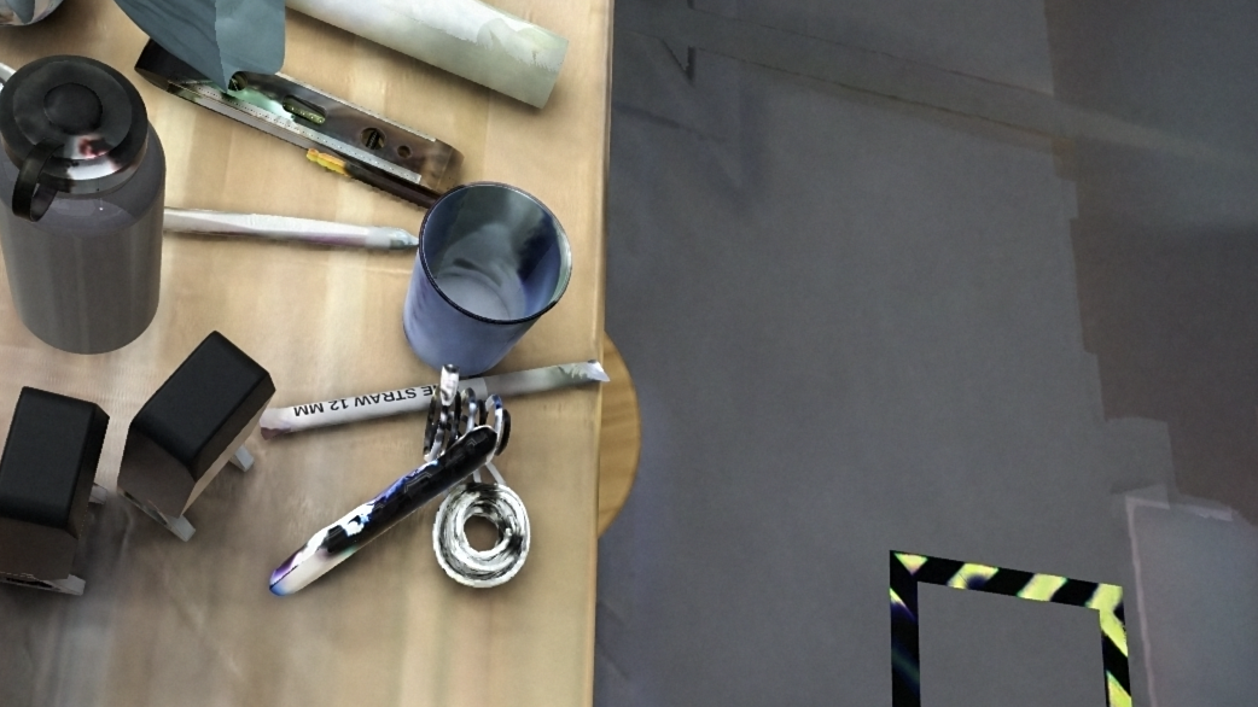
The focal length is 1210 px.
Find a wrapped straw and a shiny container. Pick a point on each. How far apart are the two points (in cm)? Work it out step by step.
Wrapped straw: at (328, 414), depth ≈ 80.3 cm
Shiny container: at (482, 244), depth ≈ 83.2 cm
Gap across the image ≈ 15.6 cm
Depth gap = 83.2 − 80.3 = 2.9 cm
Straight-line distance = √(gap across the image² + depth gap²) = √(15.6² + 2.9²) = 15.9 cm
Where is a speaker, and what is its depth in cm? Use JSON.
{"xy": [44, 518], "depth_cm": 58.9}
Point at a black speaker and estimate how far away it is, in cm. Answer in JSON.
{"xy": [182, 461], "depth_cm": 62.0}
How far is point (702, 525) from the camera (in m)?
1.971
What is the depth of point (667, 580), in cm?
192.6
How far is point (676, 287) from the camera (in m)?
2.084
